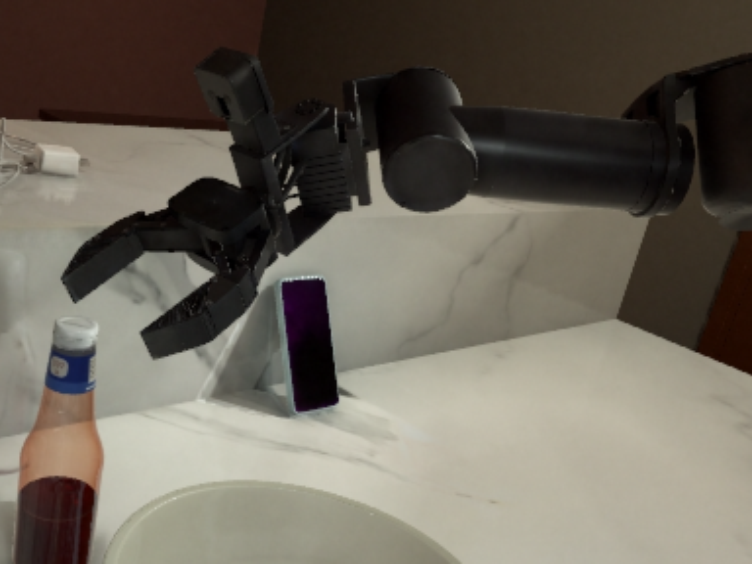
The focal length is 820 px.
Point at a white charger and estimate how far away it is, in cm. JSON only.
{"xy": [57, 157], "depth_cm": 92.0}
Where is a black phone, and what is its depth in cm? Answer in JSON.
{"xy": [302, 363], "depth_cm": 94.4}
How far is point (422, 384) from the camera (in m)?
1.09
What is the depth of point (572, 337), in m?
1.39
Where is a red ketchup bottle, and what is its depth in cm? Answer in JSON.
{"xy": [59, 480], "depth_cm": 58.3}
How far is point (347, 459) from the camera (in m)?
0.87
